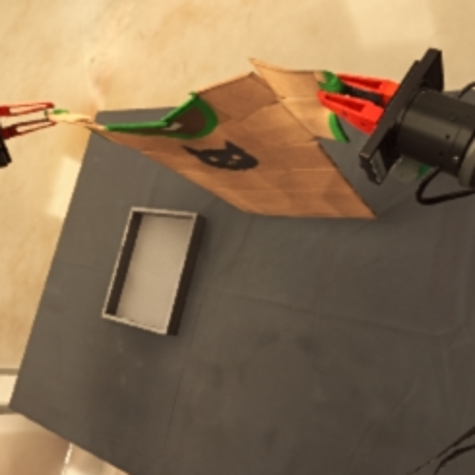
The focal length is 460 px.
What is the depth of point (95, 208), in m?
1.27
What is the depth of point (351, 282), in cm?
85.6
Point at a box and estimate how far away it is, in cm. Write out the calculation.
Position in the image: (159, 293)
Edges: (139, 327), (168, 211)
Apparent size = √((168 - 139)² + (327 - 211)²) = 120 px
True size ≈ 28.6 cm
Depth = focal length · true size / apparent size = 460 · 28.6 / 120 = 109.6 cm
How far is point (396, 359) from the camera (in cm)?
78.6
